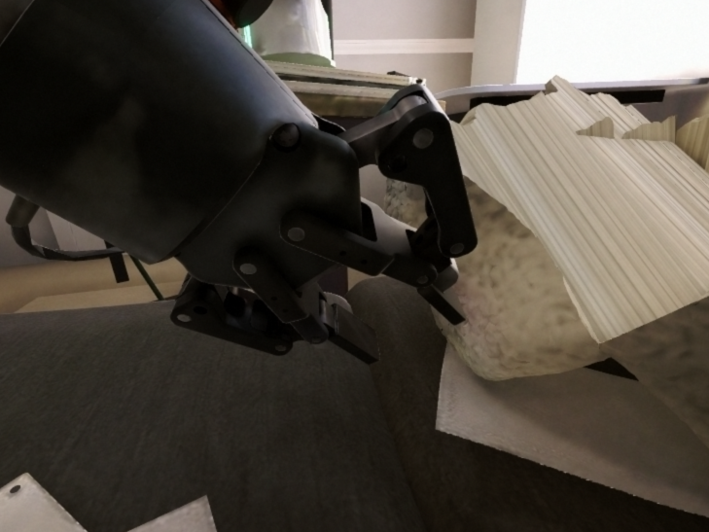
- Checking: how far is the spot at pixel column 51, row 317 from my camera right now? (Unit: inches) Round it. Use a full sentence.
- The camera is separated from the spot at pixel column 51, row 317 by 15 inches.
- Looking at this photo, what's the depth of the spot at pixel column 61, row 34? (Unit: inches) Round it. Use a full sentence.
- The photo places the spot at pixel column 61, row 34 at a depth of 2 inches.
- Quick one: depth of the spot at pixel column 76, row 432? (Unit: inches) Round it. Use a full sentence.
- From the lens, the spot at pixel column 76, row 432 is about 9 inches away.
- From the spot at pixel column 76, row 432, how far is the spot at pixel column 549, row 182? (Unit: inches) Round it. Use a full sentence.
- The estimated distance from the spot at pixel column 549, row 182 to the spot at pixel column 76, row 432 is 15 inches.
- what is distance between the spot at pixel column 51, row 317 and the spot at pixel column 583, row 424
(Unit: inches) Round it. Use a full sentence.
- The spot at pixel column 51, row 317 and the spot at pixel column 583, row 424 are 21 inches apart.
- Depth ordering question: the spot at pixel column 549, row 182 in front of the spot at pixel column 323, row 40 relative to the camera? Yes or no?
- yes
